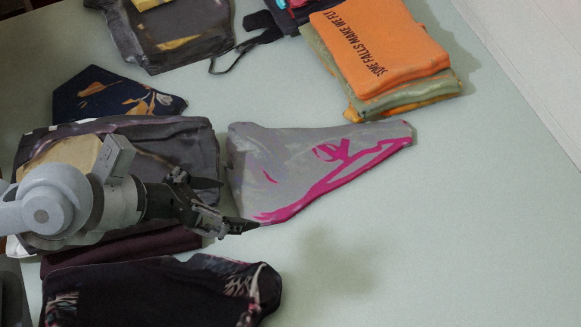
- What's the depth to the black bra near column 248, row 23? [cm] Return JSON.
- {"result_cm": 234}
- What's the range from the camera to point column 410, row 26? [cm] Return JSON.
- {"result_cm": 215}
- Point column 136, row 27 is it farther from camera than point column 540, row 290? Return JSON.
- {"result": true}
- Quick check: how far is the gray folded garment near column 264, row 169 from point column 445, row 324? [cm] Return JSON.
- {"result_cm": 44}
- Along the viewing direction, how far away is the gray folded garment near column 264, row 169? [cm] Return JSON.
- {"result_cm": 201}
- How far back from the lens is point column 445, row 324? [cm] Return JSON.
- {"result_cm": 174}
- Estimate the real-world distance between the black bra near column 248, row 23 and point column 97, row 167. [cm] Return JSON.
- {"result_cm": 84}
